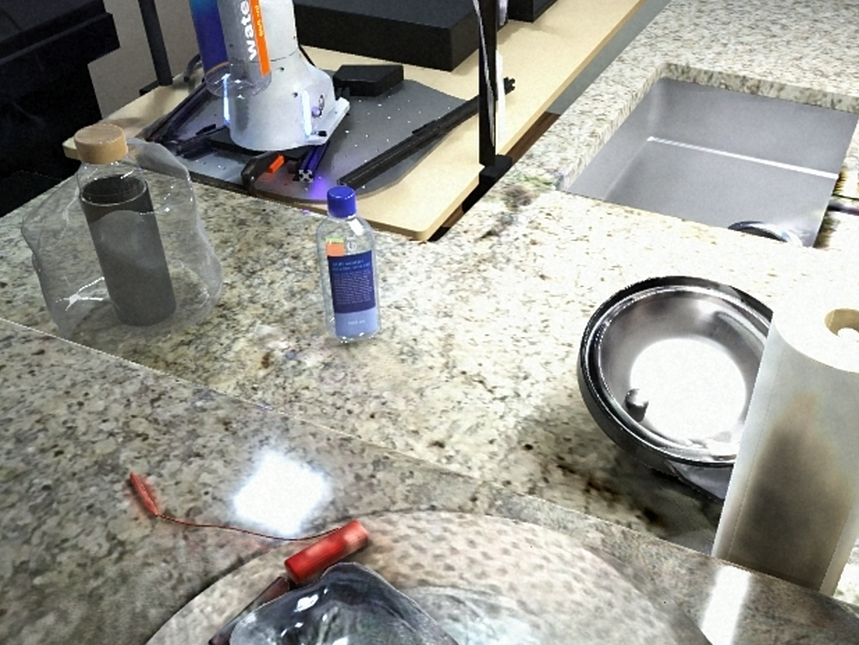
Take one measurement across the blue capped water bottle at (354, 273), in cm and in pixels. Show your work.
Real span ≈ 6.3 cm
Edges: (320, 278), (377, 271)
Span in pixels = √((377 - 320)² + (278 - 271)²) = 57 px
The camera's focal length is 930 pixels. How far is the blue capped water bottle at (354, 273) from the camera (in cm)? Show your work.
Distance = focal length · real span / span in pixels = 930 · 6.3 / 57 = 102.8 cm
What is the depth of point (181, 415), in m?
0.812
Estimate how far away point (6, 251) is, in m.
1.221
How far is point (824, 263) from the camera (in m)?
1.236
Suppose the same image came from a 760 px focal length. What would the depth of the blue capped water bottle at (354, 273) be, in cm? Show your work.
Distance = focal length · real span / span in pixels = 760 · 6.3 / 57 = 84.0 cm
